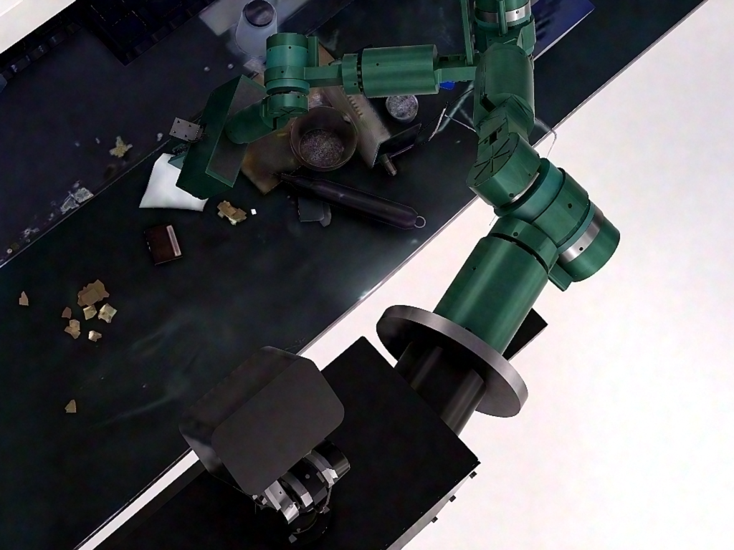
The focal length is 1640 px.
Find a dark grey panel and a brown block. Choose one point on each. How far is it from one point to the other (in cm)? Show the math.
Dark grey panel: at (309, 213), depth ≈ 231.8 cm
Brown block: at (160, 242), depth ≈ 227.1 cm
Offset in the image plane ≈ 20.9 cm
Depth offset = 231.8 − 227.1 = 4.7 cm
Straight-line distance = √(offset in the image plane² + depth offset²) = √(20.9² + 4.7²) = 21.4 cm
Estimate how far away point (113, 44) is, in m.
2.33
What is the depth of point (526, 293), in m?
1.63
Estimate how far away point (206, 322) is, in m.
2.25
